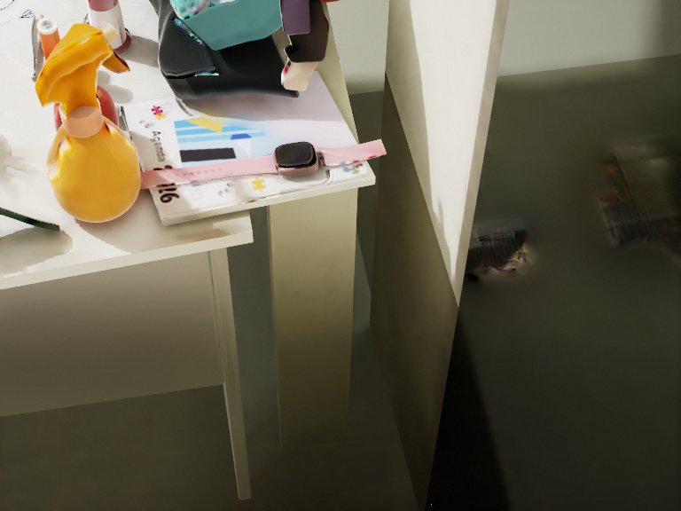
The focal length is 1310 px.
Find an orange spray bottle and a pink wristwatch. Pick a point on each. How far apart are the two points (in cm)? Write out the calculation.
Orange spray bottle: pixel (113, 173), depth ≈ 118.0 cm
Pink wristwatch: pixel (303, 162), depth ≈ 124.9 cm
Gap across the image ≈ 17.1 cm
Depth gap = 124.9 - 118.0 = 6.9 cm
Straight-line distance = √(gap across the image² + depth gap²) = √(17.1² + 6.9²) = 18.4 cm
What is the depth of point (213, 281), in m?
1.328
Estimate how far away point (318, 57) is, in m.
1.023
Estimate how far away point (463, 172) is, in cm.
119.0
